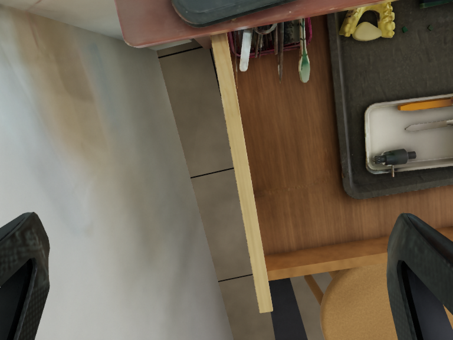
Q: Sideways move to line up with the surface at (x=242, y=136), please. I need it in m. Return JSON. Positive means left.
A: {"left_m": -0.019}
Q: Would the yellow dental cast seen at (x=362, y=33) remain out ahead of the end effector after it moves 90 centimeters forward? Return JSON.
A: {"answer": false}
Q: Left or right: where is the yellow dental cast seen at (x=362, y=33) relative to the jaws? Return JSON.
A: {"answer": "right"}
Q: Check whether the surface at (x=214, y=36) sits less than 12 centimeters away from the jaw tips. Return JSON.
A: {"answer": false}
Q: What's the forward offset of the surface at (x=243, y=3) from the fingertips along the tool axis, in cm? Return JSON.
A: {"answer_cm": 24.3}
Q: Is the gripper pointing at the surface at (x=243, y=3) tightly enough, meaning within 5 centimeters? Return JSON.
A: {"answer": true}
